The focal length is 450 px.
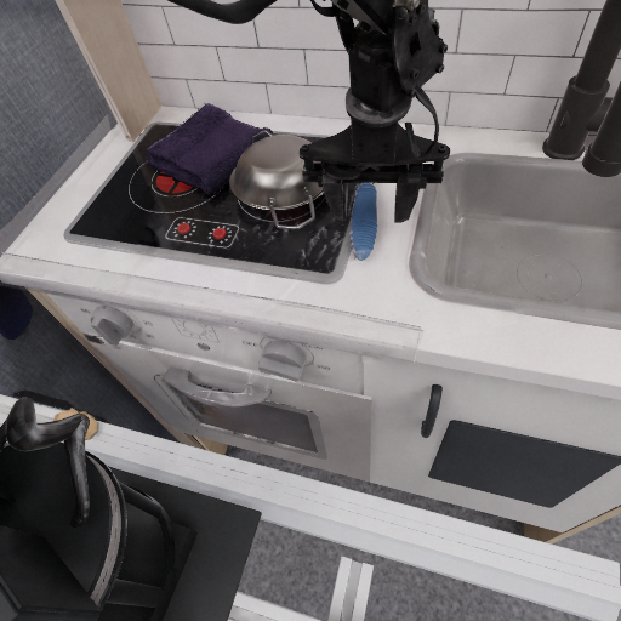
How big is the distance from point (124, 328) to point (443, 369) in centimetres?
30.2

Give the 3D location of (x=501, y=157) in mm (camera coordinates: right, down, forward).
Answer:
(183, -147, 431)

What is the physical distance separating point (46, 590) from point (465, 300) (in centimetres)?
30.0

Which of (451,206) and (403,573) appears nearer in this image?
(451,206)

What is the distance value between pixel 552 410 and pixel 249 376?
28.3 centimetres

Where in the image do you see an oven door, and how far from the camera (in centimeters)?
[263,411], 56.3 centimeters

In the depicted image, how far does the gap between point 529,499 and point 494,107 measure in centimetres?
45.1

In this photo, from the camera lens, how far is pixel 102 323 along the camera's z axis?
17.04 inches

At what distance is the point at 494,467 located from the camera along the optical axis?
495 millimetres

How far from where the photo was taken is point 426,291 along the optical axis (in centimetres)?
35.5

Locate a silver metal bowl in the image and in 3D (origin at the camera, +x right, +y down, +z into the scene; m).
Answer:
[255, 175], at (-0.049, -0.119, 0.397)

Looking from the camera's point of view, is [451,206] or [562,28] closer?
[562,28]

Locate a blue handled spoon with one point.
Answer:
(360,229)

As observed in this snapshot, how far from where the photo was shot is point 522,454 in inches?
17.49

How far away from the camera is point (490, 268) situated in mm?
443

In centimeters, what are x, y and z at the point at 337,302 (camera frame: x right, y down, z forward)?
(2.2, -0.6, 36.0)

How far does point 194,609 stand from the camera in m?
0.245

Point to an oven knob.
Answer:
[290,365]

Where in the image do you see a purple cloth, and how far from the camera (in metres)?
(206, 164), 0.452 metres

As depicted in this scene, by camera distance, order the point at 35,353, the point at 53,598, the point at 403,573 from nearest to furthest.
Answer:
the point at 53,598, the point at 35,353, the point at 403,573

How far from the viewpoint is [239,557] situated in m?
0.257

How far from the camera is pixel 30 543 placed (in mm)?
170
